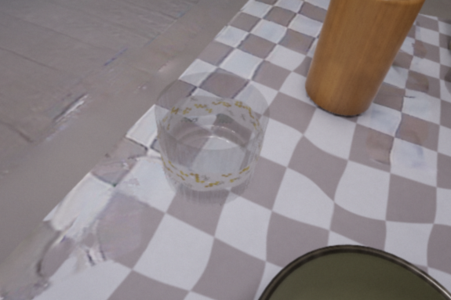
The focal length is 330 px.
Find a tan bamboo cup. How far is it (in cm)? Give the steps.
Pixel: (340, 87)
Edges: (324, 21), (396, 57)
Span in pixels = √((396 − 324)² + (57 − 21)²) = 80 px
Real span ≈ 6.9 cm
Distance = focal length × real span ÷ span in pixels = 330 × 6.9 ÷ 80 = 28.5 cm
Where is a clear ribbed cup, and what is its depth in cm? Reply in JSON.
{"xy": [224, 124], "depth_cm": 27.3}
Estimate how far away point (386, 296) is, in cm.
13.4
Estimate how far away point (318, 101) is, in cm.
32.8
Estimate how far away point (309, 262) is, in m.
0.12
